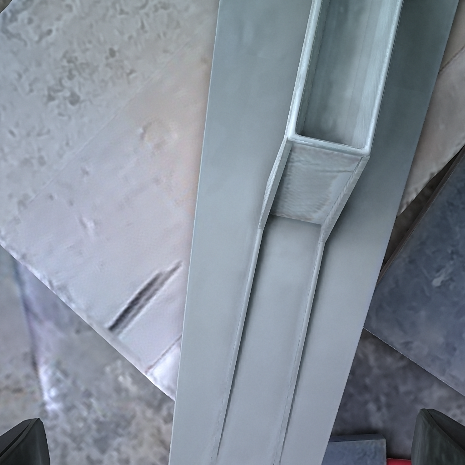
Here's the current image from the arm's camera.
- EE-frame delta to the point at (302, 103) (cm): 3.2 to the right, 5.1 up and 12.3 forward
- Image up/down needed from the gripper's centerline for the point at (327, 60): up
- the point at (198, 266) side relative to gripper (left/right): left
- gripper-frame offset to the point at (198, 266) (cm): 1.1 to the left, 2.2 down and 13.0 forward
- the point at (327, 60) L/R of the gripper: right
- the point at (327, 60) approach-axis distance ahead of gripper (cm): 13.2
